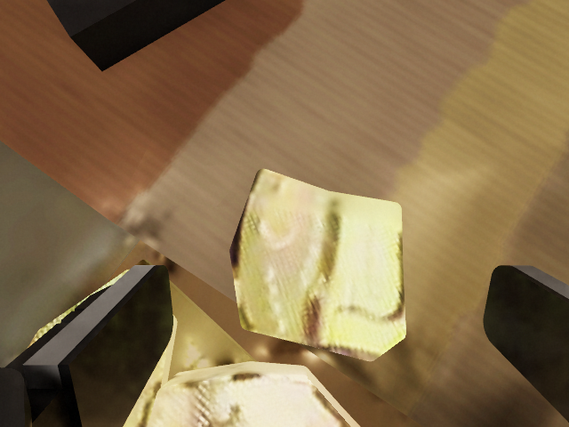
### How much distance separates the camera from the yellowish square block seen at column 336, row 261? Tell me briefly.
I'd say 11.5 cm.

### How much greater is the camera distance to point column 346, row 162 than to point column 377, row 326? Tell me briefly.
The gap is 2.3 cm.

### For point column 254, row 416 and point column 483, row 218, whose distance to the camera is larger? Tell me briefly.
Point column 483, row 218 is the farther one.

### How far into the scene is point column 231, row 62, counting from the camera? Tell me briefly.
Point column 231, row 62 sits about 14.3 cm away.

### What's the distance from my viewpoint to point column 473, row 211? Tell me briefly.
The camera is 12.8 cm from point column 473, row 211.

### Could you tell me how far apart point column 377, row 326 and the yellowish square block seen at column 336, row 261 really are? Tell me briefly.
approx 2.7 cm

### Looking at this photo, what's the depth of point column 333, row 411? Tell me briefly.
It's roughly 10.1 cm from the lens.

